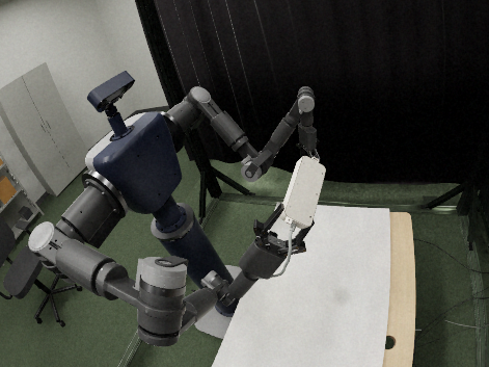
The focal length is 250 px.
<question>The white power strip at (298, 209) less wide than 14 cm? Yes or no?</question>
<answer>Yes.</answer>
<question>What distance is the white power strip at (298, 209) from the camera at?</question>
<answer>52.4 cm.</answer>
